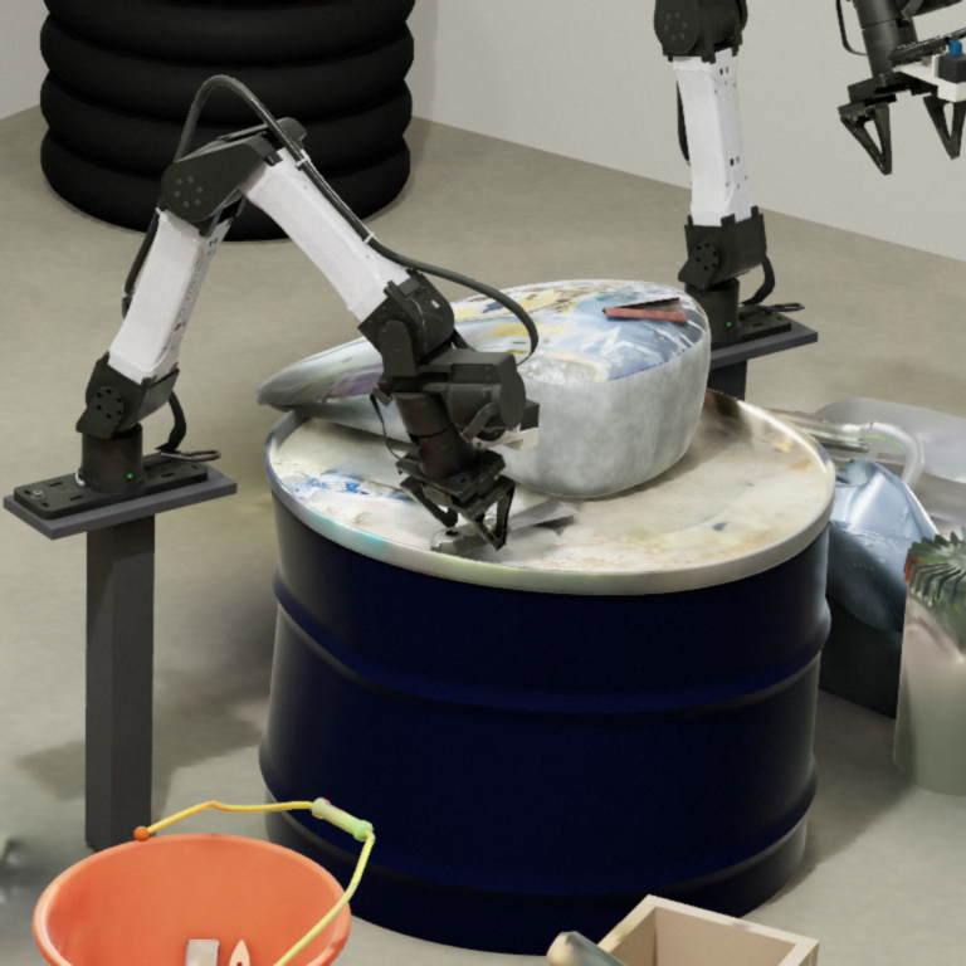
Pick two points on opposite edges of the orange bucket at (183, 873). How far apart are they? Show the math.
Actual size: about 13.8 cm
Opposite edges: (203, 802), (203, 939)
Size in pixels = 939 - 802 = 137 px
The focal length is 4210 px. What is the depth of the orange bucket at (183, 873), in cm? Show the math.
Depth = focal length * actual size / size in pixels = 4210 * 13.8 / 137 = 424.1 cm
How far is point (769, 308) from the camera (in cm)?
479.6
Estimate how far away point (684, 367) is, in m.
4.403
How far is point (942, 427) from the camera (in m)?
5.314
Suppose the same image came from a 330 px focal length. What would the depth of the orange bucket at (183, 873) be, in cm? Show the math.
Depth = focal length * actual size / size in pixels = 330 * 13.8 / 137 = 33.2 cm
